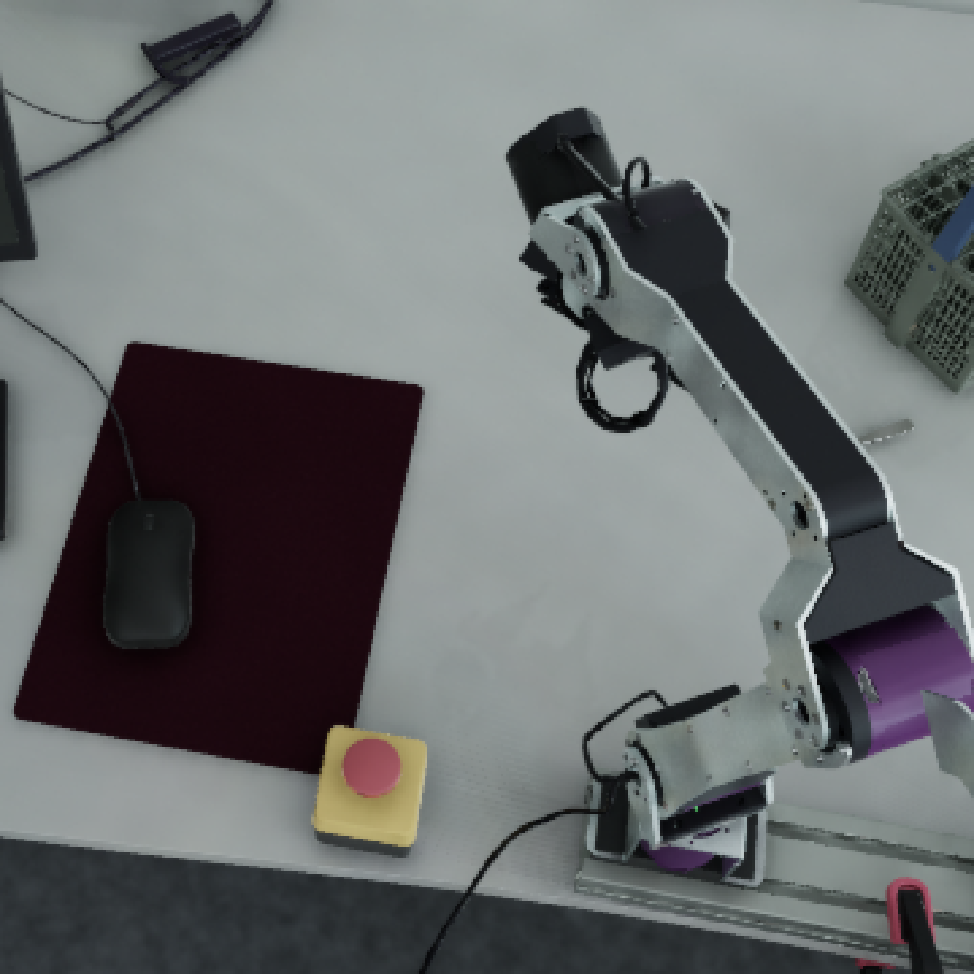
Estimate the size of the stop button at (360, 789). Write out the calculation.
Real span ≈ 7.1 cm
Edge pixels: (319, 782), (421, 800)
Span in pixels = √((421 - 319)² + (800 - 782)²) = 104 px
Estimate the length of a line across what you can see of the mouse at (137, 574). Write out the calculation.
Real span ≈ 6.3 cm
Edge pixels: (105, 573), (188, 576)
Span in pixels = √((188 - 105)² + (576 - 573)²) = 83 px
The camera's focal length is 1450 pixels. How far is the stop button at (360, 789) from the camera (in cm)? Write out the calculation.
Distance from the camera = focal length × real span / span in pixels = 1450 × 7.1 / 104 = 99.0 cm
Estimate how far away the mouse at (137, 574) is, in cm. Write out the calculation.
Distance from the camera = focal length × real span / span in pixels = 1450 × 6.3 / 83 = 110.1 cm
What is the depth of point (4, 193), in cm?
118.6
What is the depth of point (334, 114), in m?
1.377
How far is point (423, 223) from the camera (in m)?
1.311
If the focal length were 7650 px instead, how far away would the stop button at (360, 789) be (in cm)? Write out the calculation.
Distance from the camera = focal length × real span / span in pixels = 7650 × 7.1 / 104 = 522.3 cm
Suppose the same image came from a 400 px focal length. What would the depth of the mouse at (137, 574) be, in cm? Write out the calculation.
Distance from the camera = focal length × real span / span in pixels = 400 × 6.3 / 83 = 30.4 cm
